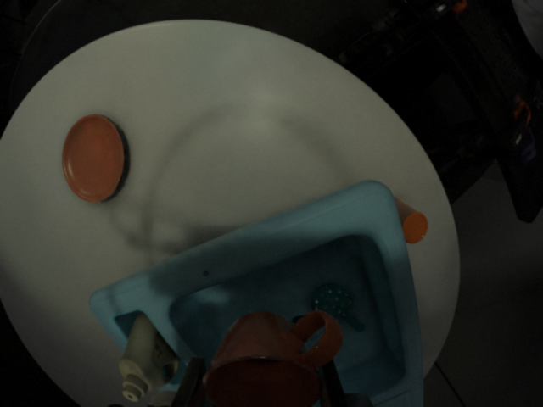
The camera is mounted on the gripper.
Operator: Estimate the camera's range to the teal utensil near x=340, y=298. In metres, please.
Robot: about 0.22 m
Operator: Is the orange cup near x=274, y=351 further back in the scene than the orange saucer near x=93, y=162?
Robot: no
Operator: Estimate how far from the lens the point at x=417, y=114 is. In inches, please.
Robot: about 49 in
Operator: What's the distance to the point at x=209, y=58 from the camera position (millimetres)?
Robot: about 219 mm
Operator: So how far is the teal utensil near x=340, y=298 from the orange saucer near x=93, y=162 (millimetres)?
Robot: about 303 mm
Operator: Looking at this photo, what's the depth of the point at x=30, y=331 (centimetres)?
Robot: about 31 cm
